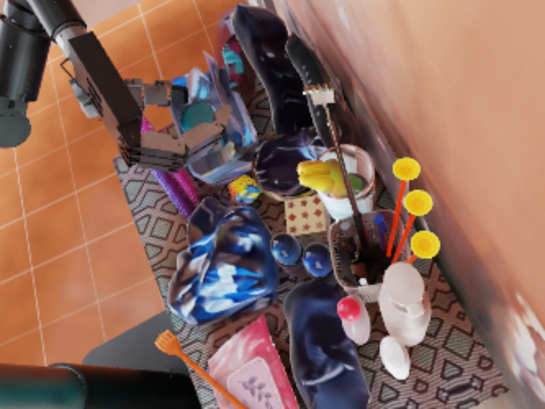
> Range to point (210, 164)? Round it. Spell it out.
Seventy-nine centimetres.
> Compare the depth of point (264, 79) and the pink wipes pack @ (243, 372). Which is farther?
Point (264, 79).
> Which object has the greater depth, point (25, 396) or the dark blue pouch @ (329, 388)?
Point (25, 396).
